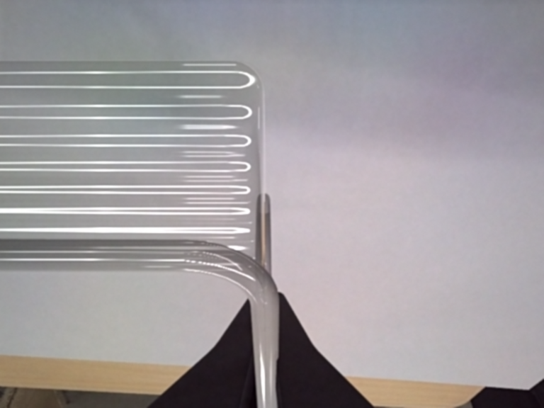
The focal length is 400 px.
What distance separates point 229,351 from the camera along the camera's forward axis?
75 millimetres

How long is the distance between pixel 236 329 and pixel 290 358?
0.017 metres

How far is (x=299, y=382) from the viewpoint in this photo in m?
0.064

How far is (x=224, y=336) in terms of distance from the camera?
82 mm

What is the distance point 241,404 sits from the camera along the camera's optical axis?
0.062 m

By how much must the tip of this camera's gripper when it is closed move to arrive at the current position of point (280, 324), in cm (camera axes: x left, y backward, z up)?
(-0.3, 2.7, 0.4)

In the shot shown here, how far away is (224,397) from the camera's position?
2.38 inches

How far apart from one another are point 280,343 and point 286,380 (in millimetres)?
13

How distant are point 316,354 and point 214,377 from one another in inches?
0.76

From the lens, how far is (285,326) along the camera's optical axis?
87 mm

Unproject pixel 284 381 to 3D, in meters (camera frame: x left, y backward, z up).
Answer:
(-0.002, -0.065, -0.028)

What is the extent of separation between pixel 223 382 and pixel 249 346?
1.3 centimetres

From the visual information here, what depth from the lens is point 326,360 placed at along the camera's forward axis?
0.235ft

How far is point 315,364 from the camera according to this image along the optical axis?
2.76 inches

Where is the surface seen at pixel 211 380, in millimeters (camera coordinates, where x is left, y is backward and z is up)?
(10, -65, -28)

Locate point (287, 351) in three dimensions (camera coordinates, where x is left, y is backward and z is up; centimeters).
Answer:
(-0.3, -7.5, -2.7)

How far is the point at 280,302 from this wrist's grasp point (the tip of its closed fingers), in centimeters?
1.5

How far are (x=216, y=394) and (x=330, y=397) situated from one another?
0.017m

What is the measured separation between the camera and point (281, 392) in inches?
2.44
